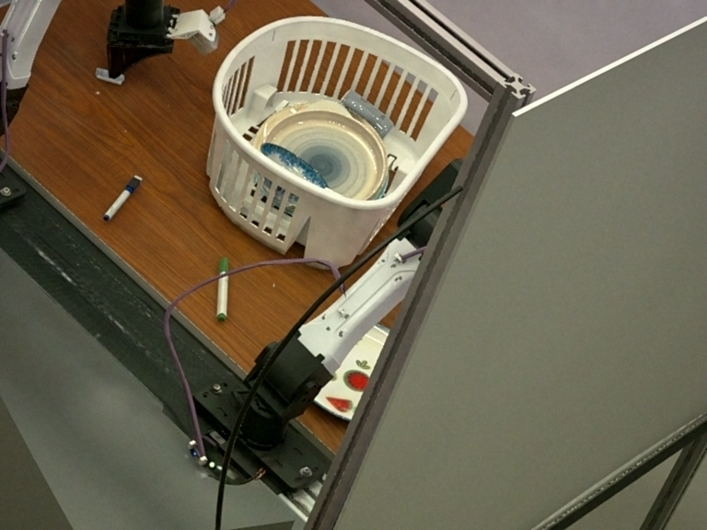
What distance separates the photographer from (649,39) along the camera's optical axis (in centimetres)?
404.5

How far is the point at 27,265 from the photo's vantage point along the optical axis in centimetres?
382.9

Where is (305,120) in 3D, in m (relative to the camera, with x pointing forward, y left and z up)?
(4.155, 0.072, 0.216)

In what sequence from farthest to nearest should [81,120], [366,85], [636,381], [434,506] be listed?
[366,85] > [81,120] > [636,381] > [434,506]

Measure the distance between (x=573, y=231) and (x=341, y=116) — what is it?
1.070 m

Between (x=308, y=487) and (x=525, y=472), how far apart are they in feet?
0.964

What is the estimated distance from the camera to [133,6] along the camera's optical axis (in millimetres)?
4074

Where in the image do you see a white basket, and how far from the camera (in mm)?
[327,231], 3940 mm

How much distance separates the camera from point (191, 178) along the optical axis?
4.076m

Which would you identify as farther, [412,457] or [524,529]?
[524,529]

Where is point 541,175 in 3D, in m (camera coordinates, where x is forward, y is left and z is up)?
(2.947, -0.200, 0.095)

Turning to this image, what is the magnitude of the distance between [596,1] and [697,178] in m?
0.799

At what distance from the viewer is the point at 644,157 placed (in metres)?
3.153

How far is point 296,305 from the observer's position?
12.929 ft

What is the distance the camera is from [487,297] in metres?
3.067

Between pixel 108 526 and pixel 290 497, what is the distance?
27.1 centimetres

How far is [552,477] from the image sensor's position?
3.723 metres

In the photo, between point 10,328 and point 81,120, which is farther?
point 81,120
